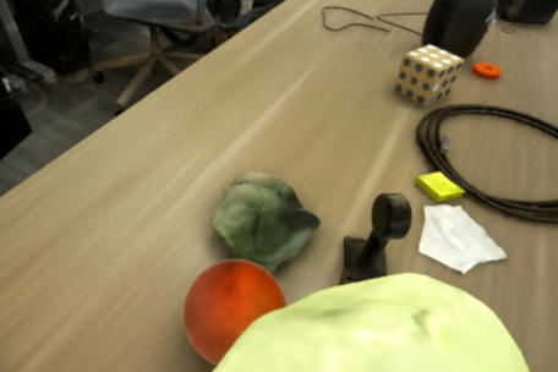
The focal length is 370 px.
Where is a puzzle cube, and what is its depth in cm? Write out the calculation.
Location: (432, 65)
Opposite edges: (414, 101), (438, 47)
Size in the image = √((438 − 414)² + (101 − 47)²) = 59 px
True size ≈ 8.0 cm
Depth = focal length × true size / size in the image = 370 × 8.0 / 59 = 50.2 cm
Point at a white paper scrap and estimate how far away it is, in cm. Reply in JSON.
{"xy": [448, 226], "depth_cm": 37.0}
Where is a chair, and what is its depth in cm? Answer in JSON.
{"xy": [169, 15], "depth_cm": 138.7}
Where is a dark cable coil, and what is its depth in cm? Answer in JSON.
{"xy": [439, 163], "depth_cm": 43.0}
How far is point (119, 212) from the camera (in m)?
0.38
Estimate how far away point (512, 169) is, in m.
0.43
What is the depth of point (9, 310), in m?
0.30
